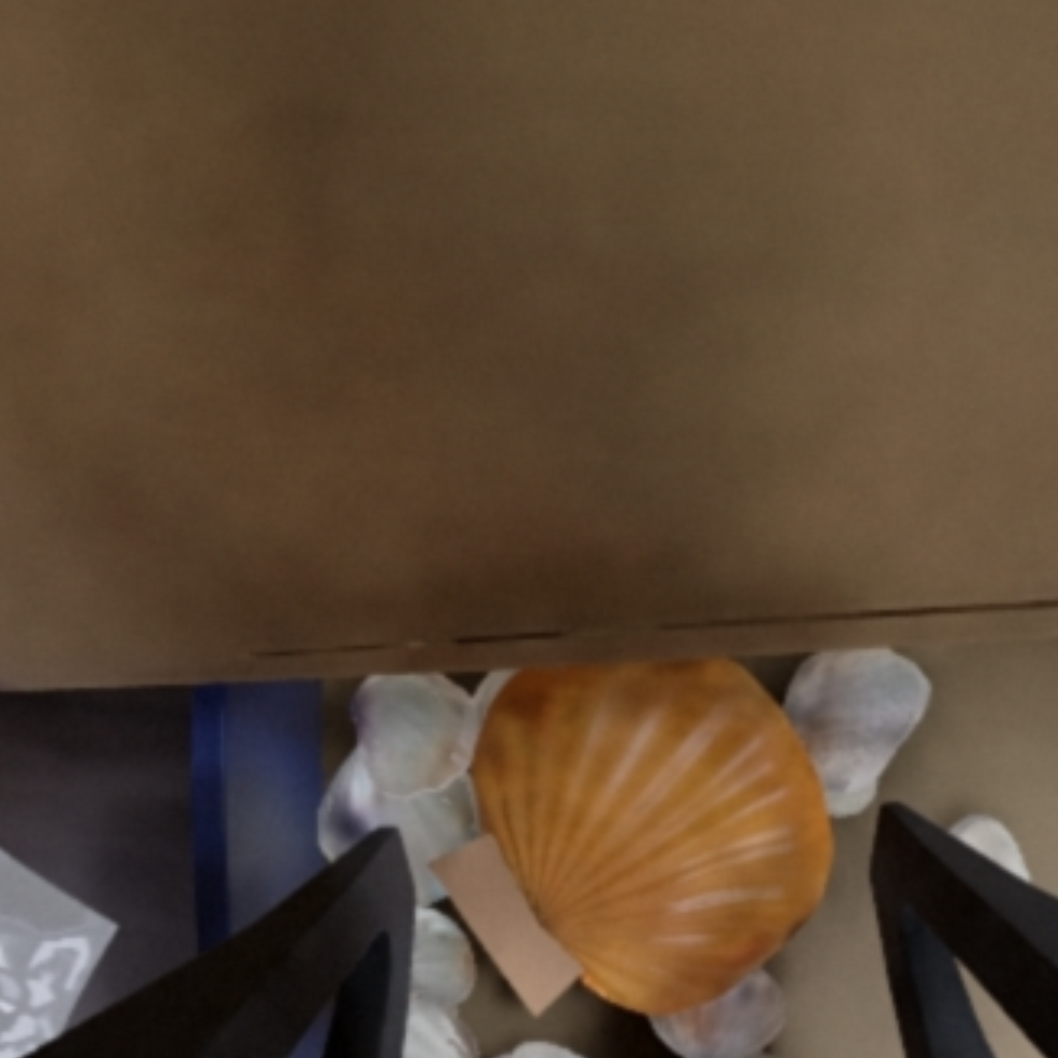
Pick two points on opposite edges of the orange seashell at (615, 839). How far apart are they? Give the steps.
Actual span ≈ 6.1 cm
Opposite edges: (458, 849), (830, 827)
Span in pixels = √((830 - 458)² + (849 - 827)²) = 373 px
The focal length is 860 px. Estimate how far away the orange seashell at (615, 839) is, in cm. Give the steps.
Distance from the camera = focal length · actual span / span in pixels = 860 · 6.1 / 373 = 14.1 cm
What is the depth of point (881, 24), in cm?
3.8
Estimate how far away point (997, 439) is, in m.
0.071
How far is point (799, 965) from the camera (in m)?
0.144
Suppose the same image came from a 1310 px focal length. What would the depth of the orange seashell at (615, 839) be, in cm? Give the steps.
Distance from the camera = focal length · actual span / span in pixels = 1310 · 6.1 / 373 = 21.4 cm
